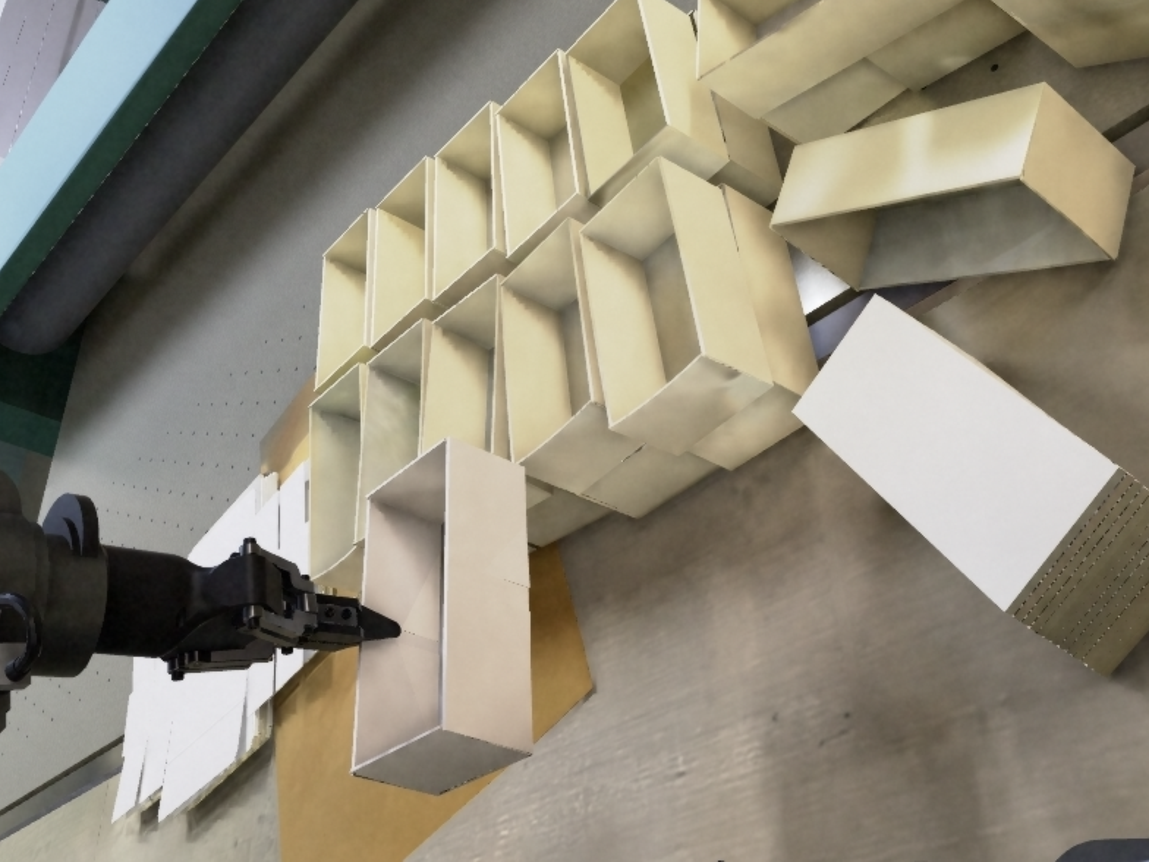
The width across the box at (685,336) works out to 3.7 in.
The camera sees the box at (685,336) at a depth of 30.1 in.
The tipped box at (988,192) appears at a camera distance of 27.0 in.
